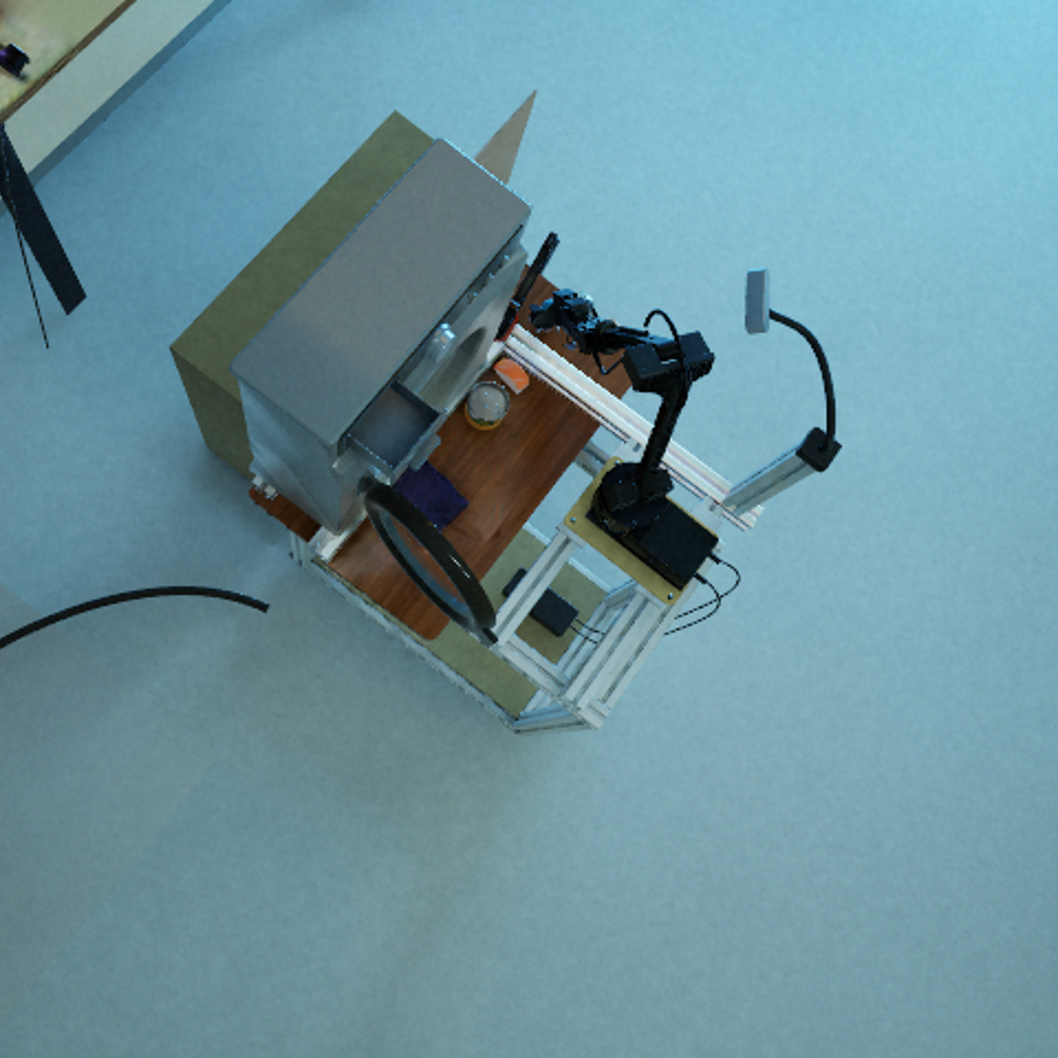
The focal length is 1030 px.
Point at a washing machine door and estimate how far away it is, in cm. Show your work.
Pixel: (426, 558)
Edge pixels: (365, 488), (493, 630)
Span in the image = sqrt((493 - 365)^2 + (630 - 488)^2) = 191 px
True span ≈ 24.9 cm
Distance from the camera = focal length * true span / span in the image = 1030 * 24.9 / 191 = 134.3 cm
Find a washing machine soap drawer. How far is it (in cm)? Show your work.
Pixel: (378, 435)
Edge pixels: (372, 464), (426, 401)
Span in the image = sqrt((426 - 372)^2 + (464 - 401)^2) = 83 px
True span ≈ 9.8 cm
Distance from the camera = focal length * true span / span in the image = 1030 * 9.8 / 83 = 121.6 cm
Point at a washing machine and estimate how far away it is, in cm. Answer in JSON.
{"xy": [400, 258], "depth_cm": 117.3}
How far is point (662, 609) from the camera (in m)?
1.662
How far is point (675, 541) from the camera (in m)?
1.548
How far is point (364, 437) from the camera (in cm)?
119.4
